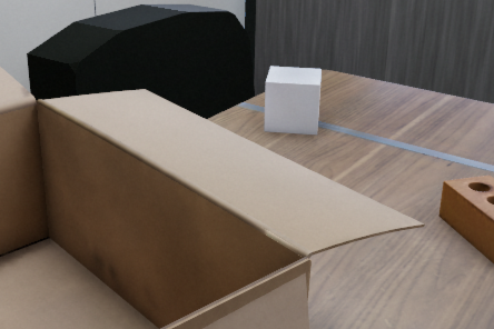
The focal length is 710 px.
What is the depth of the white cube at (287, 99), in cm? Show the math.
Physical size ~ 6.5 cm
Edges: (264, 98), (319, 102)
Apparent size = sqrt((319 - 264)**2 + (102 - 98)**2) = 55 px
Depth = focal length * physical size / apparent size = 710 * 6.5 / 55 = 83.9 cm
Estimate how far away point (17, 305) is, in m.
0.534
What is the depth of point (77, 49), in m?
1.783
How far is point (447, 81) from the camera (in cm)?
213.4
